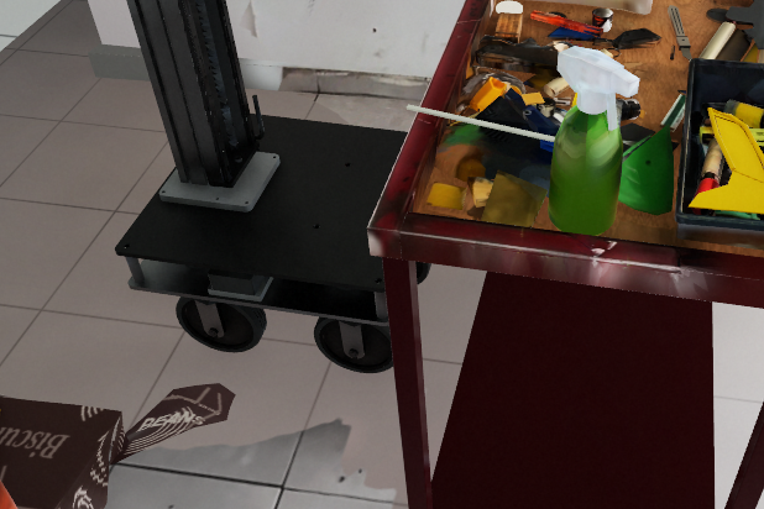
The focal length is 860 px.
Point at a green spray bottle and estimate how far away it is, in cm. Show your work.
Position in the image: (590, 158)
Opposite edges: (555, 138), (622, 143)
Span in the image = sqrt((622 - 555)^2 + (143 - 138)^2) = 67 px
Actual span ≈ 7.0 cm
Depth = focal length * actual span / span in the image = 860 * 7.0 / 67 = 89.9 cm
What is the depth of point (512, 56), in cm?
117.9
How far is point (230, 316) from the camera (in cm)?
180.2
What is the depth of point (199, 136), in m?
1.586
